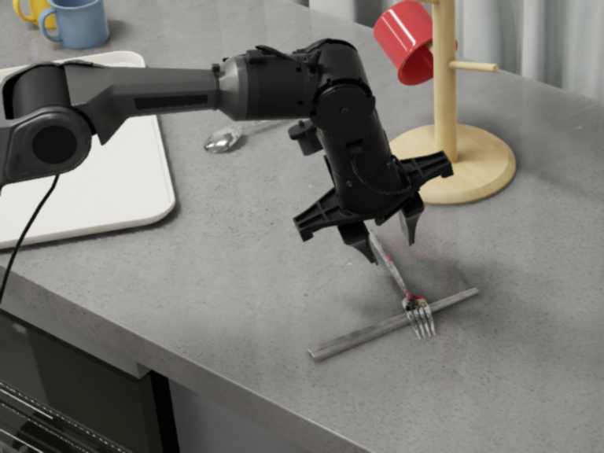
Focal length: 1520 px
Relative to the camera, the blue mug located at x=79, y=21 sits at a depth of 6.3 feet.
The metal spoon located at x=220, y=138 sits 5.7 feet from the camera.
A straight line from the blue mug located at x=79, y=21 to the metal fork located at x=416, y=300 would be 2.2 feet long.
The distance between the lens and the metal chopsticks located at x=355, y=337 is 4.8 feet.
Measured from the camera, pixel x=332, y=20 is 6.5 feet away.
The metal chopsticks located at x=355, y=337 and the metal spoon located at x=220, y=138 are 1.3 feet apart.
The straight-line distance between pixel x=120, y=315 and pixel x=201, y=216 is 0.6 feet.
